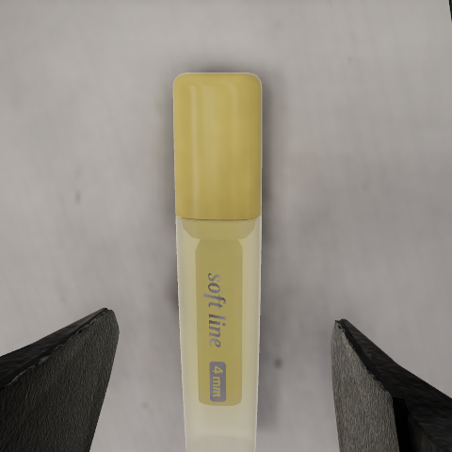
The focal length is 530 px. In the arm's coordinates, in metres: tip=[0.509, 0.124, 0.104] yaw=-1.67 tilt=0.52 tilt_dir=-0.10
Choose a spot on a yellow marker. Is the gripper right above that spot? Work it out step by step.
Yellow marker: at (232, 273)
Going straight down, the gripper lands at: (223, 285)
Offset right in the picture ≈ 0.003 m
Offset up in the picture ≈ 0.003 m
Picture right, in the arm's axes = (cos(yaw), sin(yaw)) = (cos(-1.67), sin(-1.67)) = (-0.099, -0.995)
Picture up, in the arm's axes = (-sin(yaw), cos(yaw)) = (0.995, -0.099)
Move = offset right × picture right + offset up × picture up = 0.003 × (-0.099, -0.995) + 0.003 × (0.995, -0.099) = (0.003, -0.003) m
Goal = tip + move = (0.509, 0.124) + (0.003, -0.003) = (0.512, 0.121) m
Distance to move = √(0.003² + (-0.003)²) = 0.004 m
Lined up (within 0.02 m)? 0.004 < 0.02, so yes
